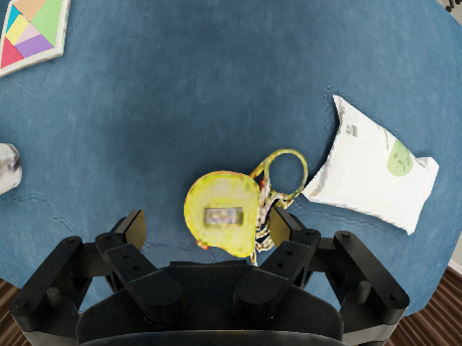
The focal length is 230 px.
Can you tell me the distance from the gripper's fingers to the tangram puzzle tray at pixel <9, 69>, in cm? -> 29.8 centimetres
Is 80 centimetres more than the distance from the fingertips to the red triangle tile at pixel <9, 51>? -> yes
Is the pointing axis of your fingers within 1.2 centimetres of the yellow tape measure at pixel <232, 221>? -> no
